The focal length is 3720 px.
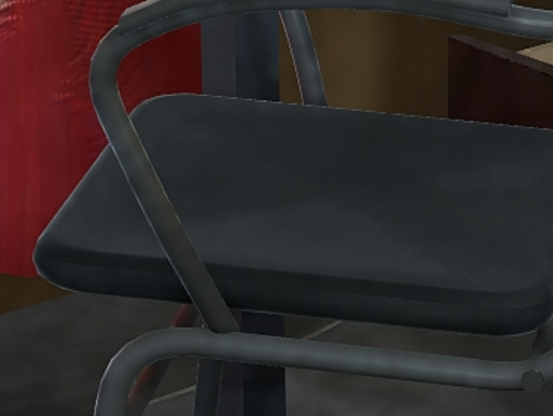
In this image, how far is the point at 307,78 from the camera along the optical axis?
3.216 m

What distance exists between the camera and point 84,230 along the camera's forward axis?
287.0 cm

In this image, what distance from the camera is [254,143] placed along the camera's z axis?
309.3cm

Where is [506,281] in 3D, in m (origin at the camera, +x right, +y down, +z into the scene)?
(0.174, 0.055, 2.805)

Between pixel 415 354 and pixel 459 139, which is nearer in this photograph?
pixel 415 354

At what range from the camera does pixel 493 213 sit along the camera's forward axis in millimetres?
2952

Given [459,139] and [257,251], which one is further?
[459,139]

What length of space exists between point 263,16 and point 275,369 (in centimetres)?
34.8

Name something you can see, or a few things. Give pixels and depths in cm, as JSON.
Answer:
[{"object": "black chair", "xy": [292, 214], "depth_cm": 294.0}]

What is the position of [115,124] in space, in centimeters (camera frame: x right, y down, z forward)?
(-11.7, -6.1, 270.4)

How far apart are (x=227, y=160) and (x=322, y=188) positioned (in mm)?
94

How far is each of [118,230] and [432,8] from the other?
14.97 inches

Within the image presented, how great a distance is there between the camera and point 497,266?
283.8cm

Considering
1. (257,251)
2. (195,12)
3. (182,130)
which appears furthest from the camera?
(182,130)

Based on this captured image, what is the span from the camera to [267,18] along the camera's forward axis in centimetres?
339.1

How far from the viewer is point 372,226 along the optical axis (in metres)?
2.921

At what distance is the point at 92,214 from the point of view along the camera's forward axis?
290.5 centimetres

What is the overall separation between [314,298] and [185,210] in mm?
187
